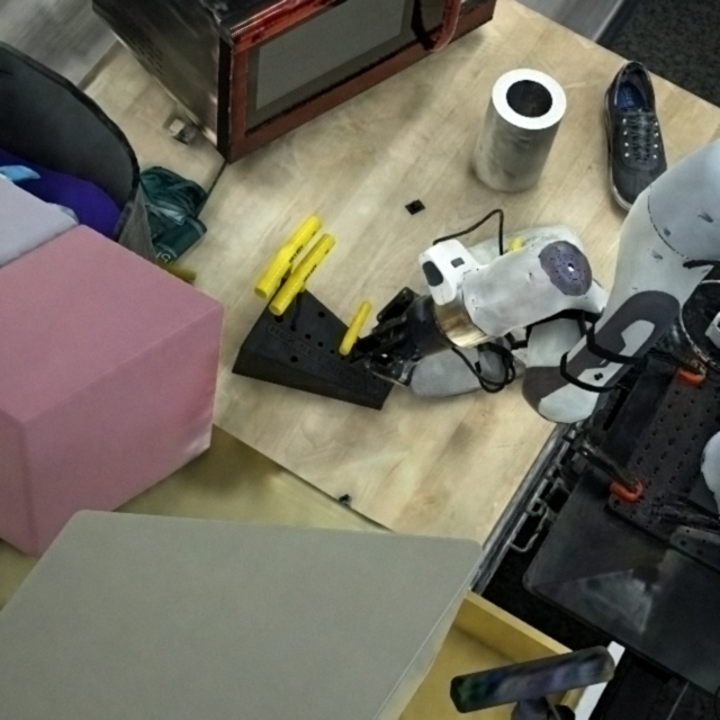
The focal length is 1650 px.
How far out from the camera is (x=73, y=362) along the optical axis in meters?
1.43

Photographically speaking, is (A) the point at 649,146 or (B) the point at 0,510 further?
(A) the point at 649,146

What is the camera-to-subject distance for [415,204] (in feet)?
7.52

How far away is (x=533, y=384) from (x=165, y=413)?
51.0cm

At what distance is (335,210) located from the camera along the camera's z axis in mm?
2281

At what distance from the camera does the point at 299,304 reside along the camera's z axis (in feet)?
6.81

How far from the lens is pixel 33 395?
1.41m

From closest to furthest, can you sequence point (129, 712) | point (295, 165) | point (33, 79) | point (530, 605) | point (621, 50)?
1. point (129, 712)
2. point (33, 79)
3. point (295, 165)
4. point (530, 605)
5. point (621, 50)

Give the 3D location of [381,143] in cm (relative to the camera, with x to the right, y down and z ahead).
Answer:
(3.1, -30.7, 234.4)

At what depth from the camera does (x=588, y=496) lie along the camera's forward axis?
224.7 cm

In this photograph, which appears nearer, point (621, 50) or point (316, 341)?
point (316, 341)

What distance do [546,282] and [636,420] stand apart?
511mm

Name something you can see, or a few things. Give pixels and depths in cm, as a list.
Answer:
- grey metal cylinder (520, 153): 224.2 cm
- large hex key (297, 279): 199.7 cm
- grey shoe (635, 150): 231.6 cm
- small hex key (348, 343): 203.8 cm

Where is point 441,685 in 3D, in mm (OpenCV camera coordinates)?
(106, 422, 2145)

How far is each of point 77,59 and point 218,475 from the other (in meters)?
1.92

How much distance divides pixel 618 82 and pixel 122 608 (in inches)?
51.90

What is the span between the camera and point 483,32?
2.46 m

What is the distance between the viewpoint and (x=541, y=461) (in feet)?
7.71
